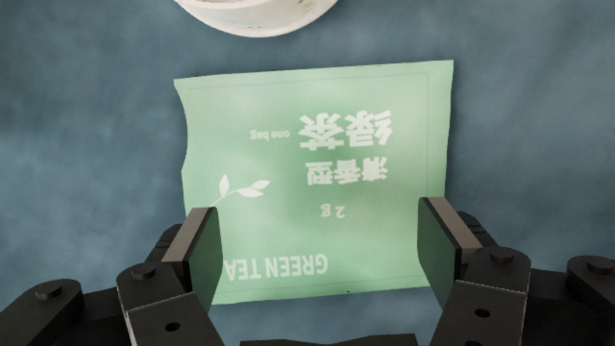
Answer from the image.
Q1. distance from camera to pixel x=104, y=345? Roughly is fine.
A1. ~10 centimetres.

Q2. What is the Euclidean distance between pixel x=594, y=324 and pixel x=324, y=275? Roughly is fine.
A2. ~11 centimetres.

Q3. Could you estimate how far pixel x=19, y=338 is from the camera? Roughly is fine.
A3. ~9 centimetres.

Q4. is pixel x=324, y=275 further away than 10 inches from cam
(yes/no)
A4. No.

